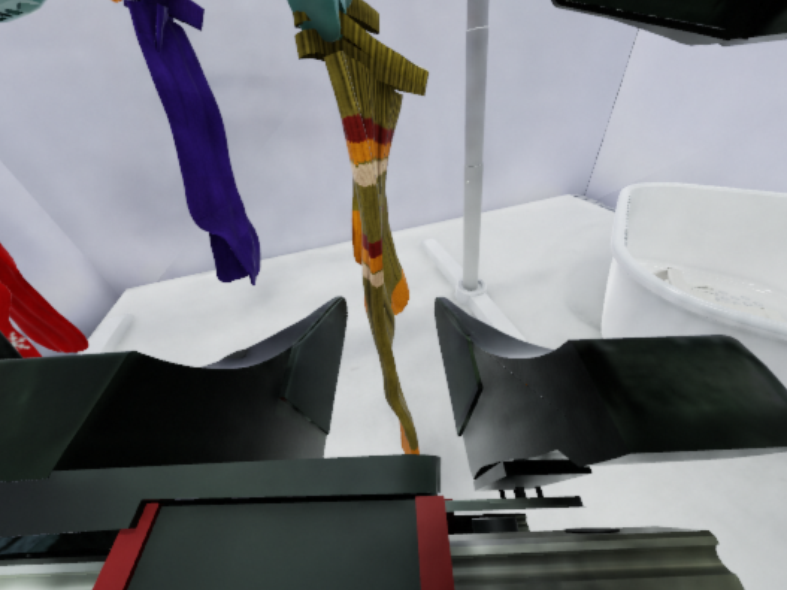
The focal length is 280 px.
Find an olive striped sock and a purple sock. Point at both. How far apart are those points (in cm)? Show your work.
Olive striped sock: at (360, 82), depth: about 10.9 cm
Purple sock: at (165, 67), depth: about 31.0 cm
Offset in the image plane: about 28.9 cm
Depth offset = 31.0 - 10.9 = 20.1 cm
Straight-line distance = sqrt(offset in the image plane^2 + depth offset^2) = sqrt(28.9^2 + 20.1^2) = 35.2 cm
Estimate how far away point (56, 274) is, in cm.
45.1
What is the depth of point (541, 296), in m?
0.46
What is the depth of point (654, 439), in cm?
2.8
